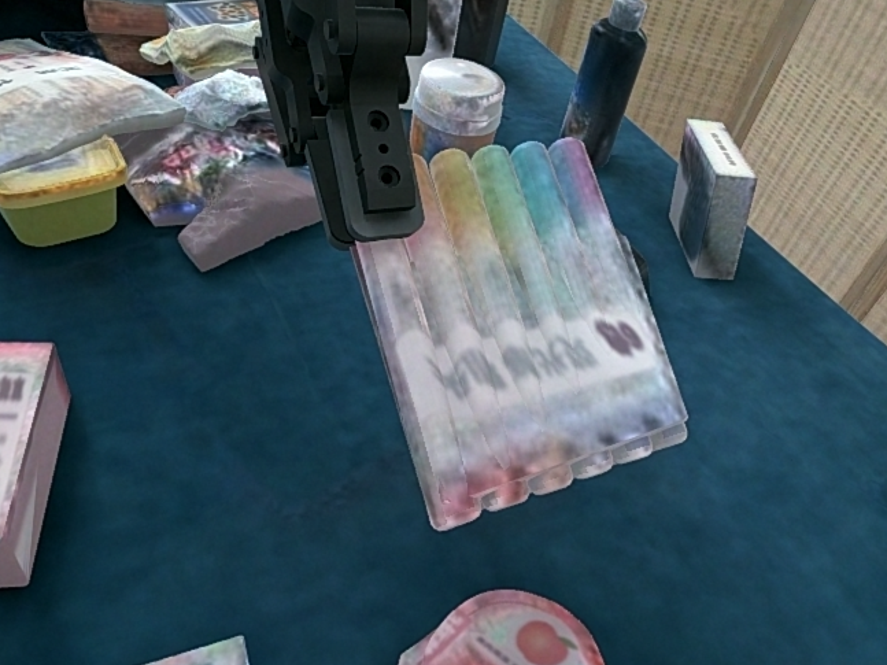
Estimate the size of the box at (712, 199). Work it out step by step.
True size: about 12.1 cm
Edge pixels: (699, 276), (725, 129)
Apparent size = sqrt((725 - 699)^2 + (276 - 129)^2) = 149 px
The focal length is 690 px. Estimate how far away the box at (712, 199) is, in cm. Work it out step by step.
Depth = focal length * true size / apparent size = 690 * 12.1 / 149 = 56.0 cm
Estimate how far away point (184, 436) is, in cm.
35.6
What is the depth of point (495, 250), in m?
0.217
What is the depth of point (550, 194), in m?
0.234
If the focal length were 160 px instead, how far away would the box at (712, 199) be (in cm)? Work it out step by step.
Depth = focal length * true size / apparent size = 160 * 12.1 / 149 = 13.0 cm
